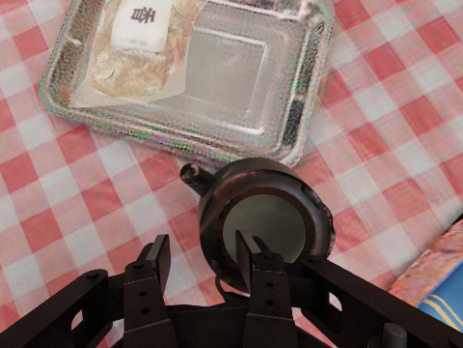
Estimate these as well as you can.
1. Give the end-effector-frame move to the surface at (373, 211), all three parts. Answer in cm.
It needs 15.8 centimetres to the right, 0.6 centimetres up and 6.3 centimetres forward.
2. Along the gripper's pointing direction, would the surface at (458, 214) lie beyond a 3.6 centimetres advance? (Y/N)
Y
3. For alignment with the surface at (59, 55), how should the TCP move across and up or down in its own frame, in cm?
Approximately 13.6 centimetres to the left and 15.2 centimetres up.
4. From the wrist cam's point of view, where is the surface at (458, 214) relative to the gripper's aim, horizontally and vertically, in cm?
Move 23.2 centimetres to the right and 0.4 centimetres up to align with the surface at (458, 214).
